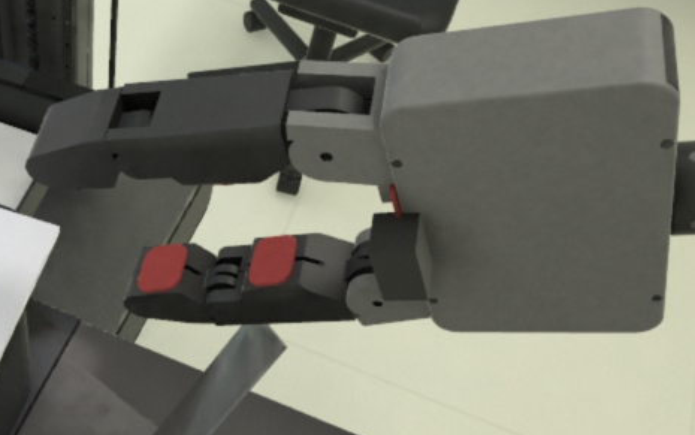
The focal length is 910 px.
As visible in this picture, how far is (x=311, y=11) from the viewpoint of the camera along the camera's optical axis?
1709 millimetres

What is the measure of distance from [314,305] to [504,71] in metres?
0.19

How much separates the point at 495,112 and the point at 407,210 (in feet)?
0.24

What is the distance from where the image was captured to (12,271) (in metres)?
0.54

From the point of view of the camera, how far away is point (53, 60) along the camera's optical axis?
4.269 feet

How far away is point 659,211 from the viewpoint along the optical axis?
42.4 centimetres

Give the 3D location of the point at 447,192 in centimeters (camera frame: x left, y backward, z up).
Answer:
(-4.3, -42.8, 1.1)

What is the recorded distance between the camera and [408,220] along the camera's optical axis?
1.445 feet

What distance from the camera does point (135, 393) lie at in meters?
0.84

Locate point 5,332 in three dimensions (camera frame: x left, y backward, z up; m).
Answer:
(0.201, -0.511, -0.067)

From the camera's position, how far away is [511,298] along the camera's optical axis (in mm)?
489

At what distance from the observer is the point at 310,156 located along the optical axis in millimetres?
422

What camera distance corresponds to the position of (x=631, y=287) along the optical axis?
0.47 m

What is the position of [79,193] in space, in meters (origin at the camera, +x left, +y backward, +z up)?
(0.417, -1.384, 0.039)
